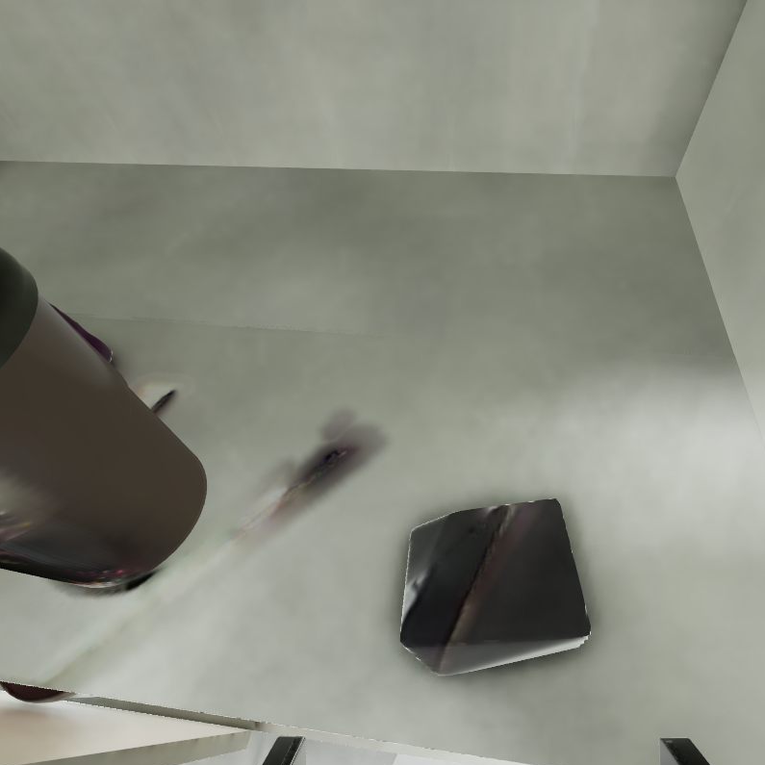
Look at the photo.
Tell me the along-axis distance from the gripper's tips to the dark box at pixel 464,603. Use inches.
2.5

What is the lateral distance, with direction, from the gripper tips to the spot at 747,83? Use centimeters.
right 19.3

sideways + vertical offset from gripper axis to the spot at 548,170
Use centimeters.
right 8.8; up 32.8

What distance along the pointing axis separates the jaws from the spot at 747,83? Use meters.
0.142

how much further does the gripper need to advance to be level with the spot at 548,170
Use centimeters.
26.2

